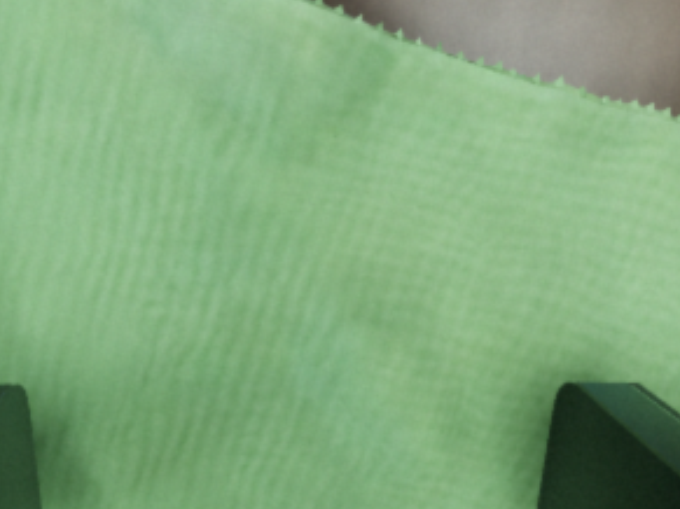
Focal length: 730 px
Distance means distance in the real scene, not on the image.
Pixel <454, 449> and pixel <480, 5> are 4.5 cm apart.
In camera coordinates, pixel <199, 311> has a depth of 7.5 cm.
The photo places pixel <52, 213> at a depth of 7.1 cm.
